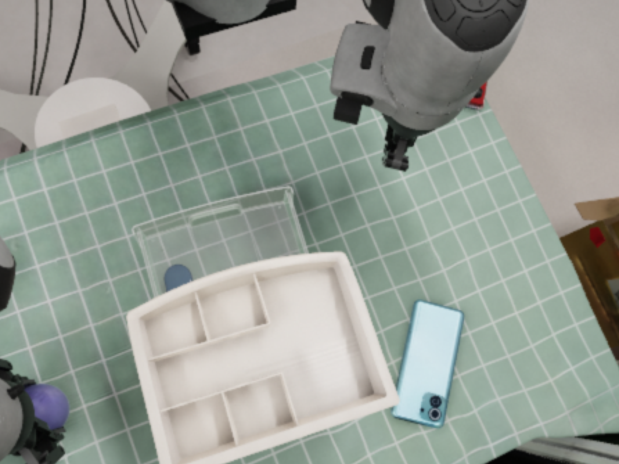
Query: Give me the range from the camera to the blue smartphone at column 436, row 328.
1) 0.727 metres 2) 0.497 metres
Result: 1
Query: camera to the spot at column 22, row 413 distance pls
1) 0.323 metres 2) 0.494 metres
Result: 2
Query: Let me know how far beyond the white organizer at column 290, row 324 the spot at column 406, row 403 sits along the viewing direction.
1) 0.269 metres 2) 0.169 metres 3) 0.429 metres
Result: 2
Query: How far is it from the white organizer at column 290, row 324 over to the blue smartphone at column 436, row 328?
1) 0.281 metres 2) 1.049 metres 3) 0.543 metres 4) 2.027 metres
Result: 1
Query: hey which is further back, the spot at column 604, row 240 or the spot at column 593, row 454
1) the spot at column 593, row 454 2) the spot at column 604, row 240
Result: 2
